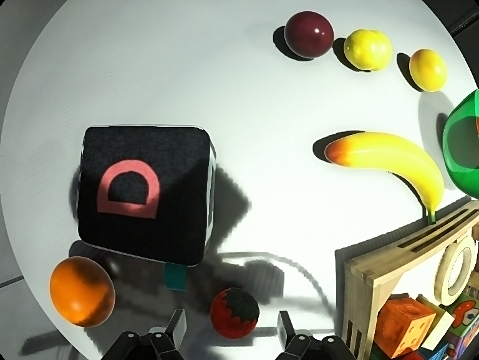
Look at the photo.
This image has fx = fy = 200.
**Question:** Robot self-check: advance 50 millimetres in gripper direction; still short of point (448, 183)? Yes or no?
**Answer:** No

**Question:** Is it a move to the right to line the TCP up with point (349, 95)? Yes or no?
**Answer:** Yes

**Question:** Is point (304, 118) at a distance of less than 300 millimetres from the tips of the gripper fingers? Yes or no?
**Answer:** Yes

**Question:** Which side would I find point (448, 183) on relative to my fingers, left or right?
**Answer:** Right

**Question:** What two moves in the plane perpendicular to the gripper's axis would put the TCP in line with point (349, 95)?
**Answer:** Right 12 centimetres and up 21 centimetres

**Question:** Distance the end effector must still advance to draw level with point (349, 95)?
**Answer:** 2 centimetres

